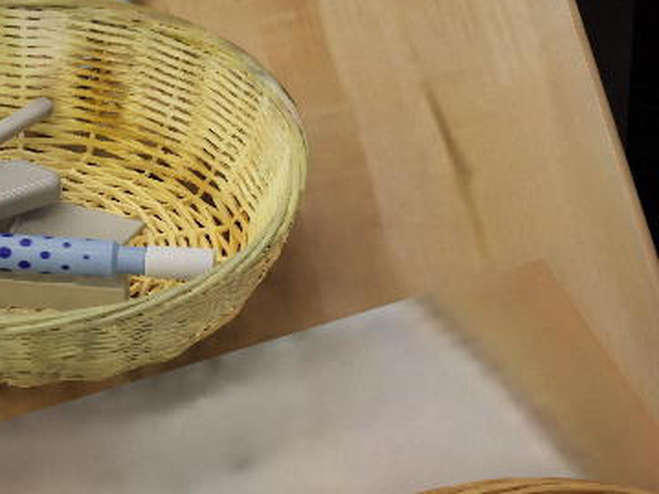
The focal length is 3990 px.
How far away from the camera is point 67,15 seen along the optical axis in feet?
4.882

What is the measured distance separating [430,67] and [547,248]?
0.103 m

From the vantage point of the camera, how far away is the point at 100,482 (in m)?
1.411

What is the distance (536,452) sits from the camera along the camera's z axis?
4.654ft

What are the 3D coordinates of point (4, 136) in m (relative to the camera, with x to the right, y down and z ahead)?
(-0.121, -0.041, 1.483)

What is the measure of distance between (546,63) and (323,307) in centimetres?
15.1

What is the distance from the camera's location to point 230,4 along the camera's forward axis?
1.570 metres

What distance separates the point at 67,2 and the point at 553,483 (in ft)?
0.935

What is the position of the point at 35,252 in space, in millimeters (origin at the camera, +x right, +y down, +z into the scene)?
(-106, 2, 1439)

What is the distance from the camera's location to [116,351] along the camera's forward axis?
1404 millimetres

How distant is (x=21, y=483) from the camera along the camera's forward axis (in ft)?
4.627

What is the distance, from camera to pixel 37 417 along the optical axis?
4.692 feet

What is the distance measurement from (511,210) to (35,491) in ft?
0.715

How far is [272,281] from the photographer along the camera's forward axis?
58.06 inches

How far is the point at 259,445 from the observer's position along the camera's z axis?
1421mm

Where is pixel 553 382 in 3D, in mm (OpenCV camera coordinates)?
(81, 49, 1440)
